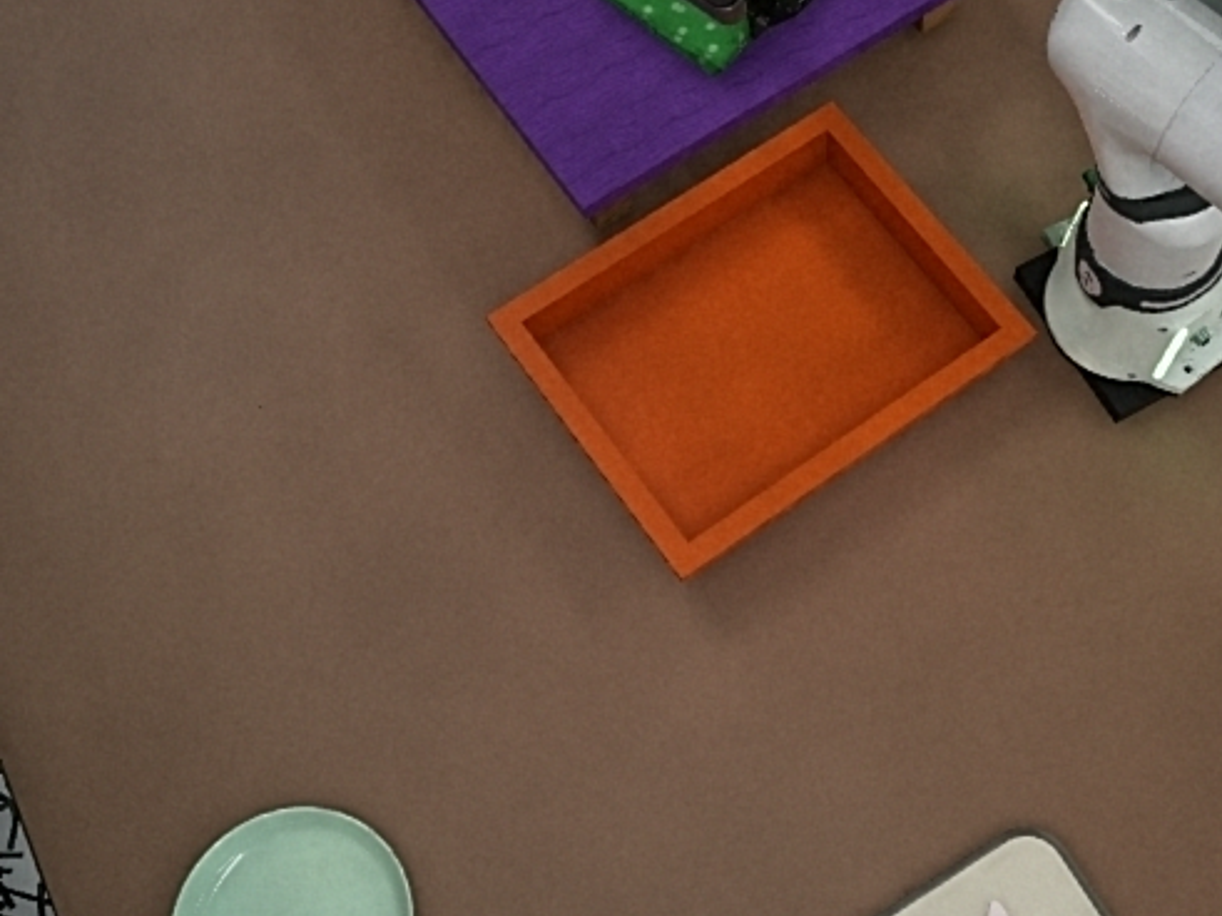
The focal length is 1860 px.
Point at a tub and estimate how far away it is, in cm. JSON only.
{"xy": [718, 436], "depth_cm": 161.6}
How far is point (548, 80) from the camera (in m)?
1.67
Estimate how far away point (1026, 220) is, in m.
1.72
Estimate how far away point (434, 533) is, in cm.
157.8
